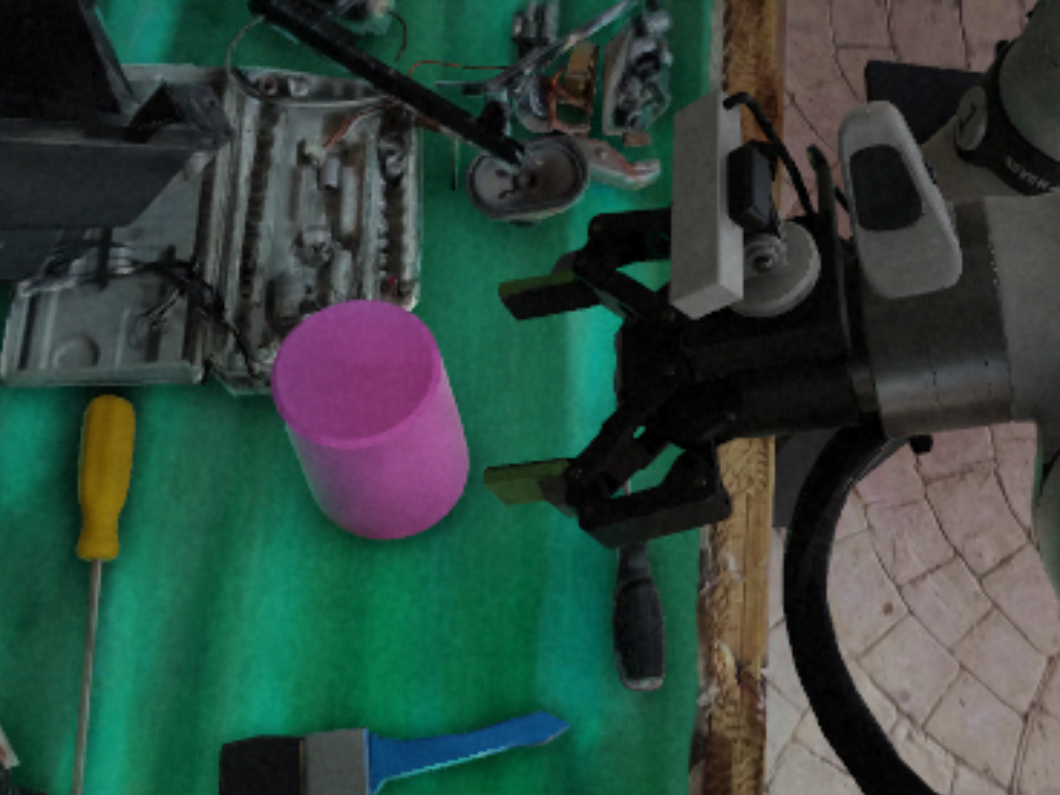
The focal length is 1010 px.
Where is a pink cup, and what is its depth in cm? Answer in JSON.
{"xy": [352, 352], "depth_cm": 55.2}
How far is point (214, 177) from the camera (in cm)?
70.0
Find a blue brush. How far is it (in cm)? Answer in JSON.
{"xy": [275, 776], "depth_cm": 59.0}
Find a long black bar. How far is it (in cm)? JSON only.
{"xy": [318, 38], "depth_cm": 72.8}
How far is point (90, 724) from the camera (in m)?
0.59
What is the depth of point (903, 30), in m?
1.90
